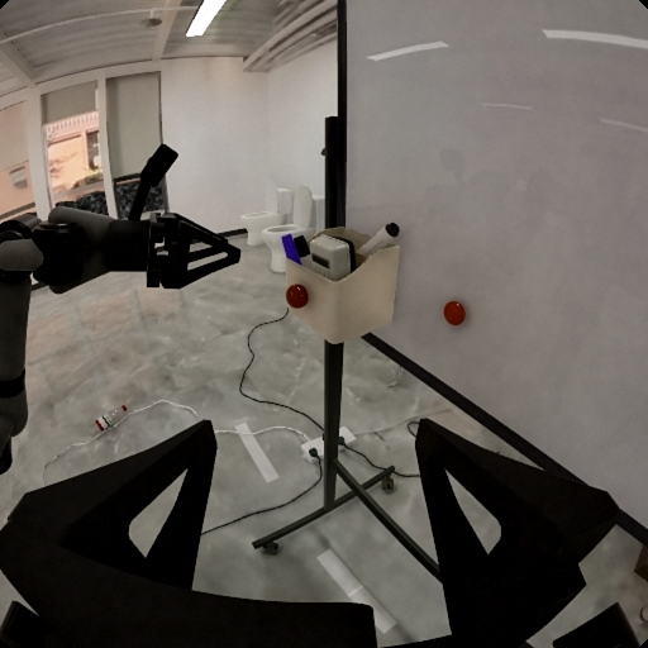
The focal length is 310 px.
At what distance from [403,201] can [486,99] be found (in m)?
0.16

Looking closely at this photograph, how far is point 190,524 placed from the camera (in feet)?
0.26

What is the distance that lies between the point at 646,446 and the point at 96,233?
1.802 feet

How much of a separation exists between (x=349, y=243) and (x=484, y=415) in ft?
0.82

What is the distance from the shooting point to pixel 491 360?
296 mm

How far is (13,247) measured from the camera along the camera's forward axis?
17.3 centimetres

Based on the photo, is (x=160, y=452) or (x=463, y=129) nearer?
(x=160, y=452)

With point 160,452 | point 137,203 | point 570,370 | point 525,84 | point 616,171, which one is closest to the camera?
point 160,452

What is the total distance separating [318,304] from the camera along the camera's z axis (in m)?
0.36

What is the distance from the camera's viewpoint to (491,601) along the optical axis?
4.6 centimetres

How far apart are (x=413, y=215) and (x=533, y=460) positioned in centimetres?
30.9

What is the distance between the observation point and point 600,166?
0.15 meters

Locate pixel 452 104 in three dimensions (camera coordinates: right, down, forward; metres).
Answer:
(0.126, -0.216, 0.235)

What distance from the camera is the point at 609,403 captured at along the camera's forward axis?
0.19 meters

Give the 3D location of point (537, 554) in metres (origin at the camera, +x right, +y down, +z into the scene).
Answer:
(0.040, 0.043, 0.037)

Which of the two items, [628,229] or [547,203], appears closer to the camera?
[628,229]

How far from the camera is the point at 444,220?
0.978 ft

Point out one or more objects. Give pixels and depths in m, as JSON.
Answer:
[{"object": "white marker pen", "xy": [390, 233], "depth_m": 0.321}, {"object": "whiteboard eraser", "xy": [333, 252], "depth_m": 0.317}, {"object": "dark metal board stand", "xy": [270, 547], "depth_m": 0.820}, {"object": "red round magnet", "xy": [294, 296], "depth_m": 0.367}]
